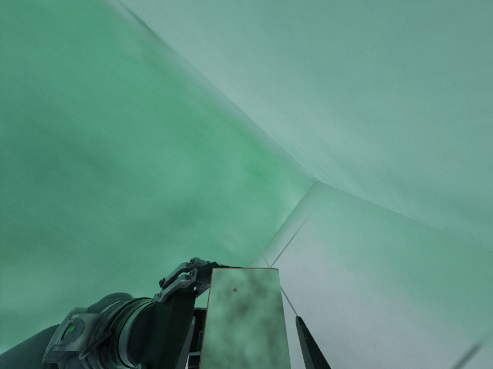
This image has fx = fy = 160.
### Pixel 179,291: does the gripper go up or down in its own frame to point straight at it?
down

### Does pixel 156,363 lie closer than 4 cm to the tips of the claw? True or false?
false

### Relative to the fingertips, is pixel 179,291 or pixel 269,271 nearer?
pixel 269,271

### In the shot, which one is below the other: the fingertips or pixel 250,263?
the fingertips

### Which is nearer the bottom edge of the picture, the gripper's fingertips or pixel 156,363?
pixel 156,363

